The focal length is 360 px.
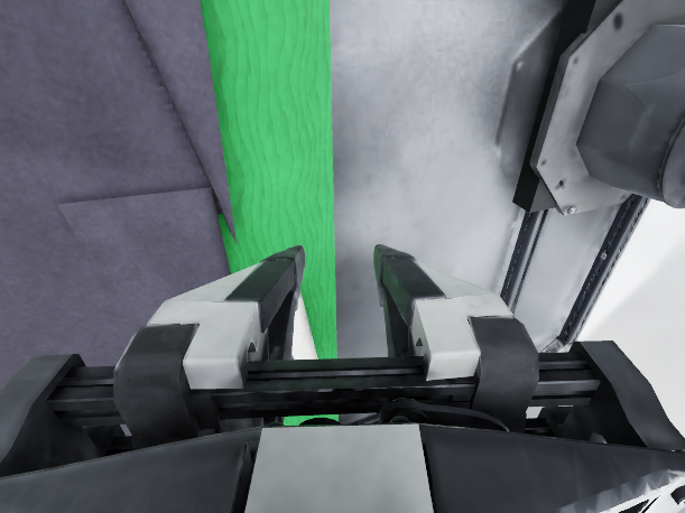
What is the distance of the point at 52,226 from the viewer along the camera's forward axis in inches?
7.15

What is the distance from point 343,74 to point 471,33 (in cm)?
10.6

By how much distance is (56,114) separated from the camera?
0.159m

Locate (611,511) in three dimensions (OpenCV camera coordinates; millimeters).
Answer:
(47, 44, 58)

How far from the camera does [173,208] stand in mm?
190

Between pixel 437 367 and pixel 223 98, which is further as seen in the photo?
pixel 223 98

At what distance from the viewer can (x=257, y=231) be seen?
22.2 cm

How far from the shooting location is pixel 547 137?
0.286m

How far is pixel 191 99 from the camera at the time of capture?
6.53 inches

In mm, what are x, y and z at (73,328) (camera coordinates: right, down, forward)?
(-151, 41, 214)

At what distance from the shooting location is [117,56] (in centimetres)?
15.4

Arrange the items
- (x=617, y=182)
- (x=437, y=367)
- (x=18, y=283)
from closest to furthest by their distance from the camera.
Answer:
(x=437, y=367), (x=18, y=283), (x=617, y=182)

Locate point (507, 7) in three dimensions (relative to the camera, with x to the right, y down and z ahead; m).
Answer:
(0.126, -0.189, 0.264)

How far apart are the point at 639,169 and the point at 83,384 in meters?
0.352

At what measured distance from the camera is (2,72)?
0.481 ft

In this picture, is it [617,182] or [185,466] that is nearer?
[185,466]

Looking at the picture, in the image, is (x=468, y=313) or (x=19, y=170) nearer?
(x=468, y=313)

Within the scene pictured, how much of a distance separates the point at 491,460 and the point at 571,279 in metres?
0.541

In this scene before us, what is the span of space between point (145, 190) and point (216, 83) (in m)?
0.064

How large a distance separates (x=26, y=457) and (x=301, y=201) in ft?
0.540

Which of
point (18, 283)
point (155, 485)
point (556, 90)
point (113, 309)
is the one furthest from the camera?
point (556, 90)

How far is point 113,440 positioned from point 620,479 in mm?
125

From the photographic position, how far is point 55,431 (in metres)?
0.087
